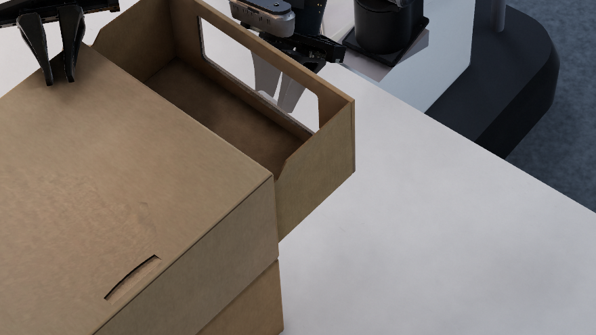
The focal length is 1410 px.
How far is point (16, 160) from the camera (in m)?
1.382
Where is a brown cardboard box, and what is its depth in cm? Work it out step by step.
Pixel: (96, 243)
Endpoints: (2, 96), (213, 318)
Size in pixels = √((213 − 2)² + (318 − 96)²) = 306 px
True size ≈ 30.9 cm
Distance from the camera = focal length × true size ÷ size in pixels = 1410 × 30.9 ÷ 306 = 142.4 cm
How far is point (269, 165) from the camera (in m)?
1.519
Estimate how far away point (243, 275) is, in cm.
141.8
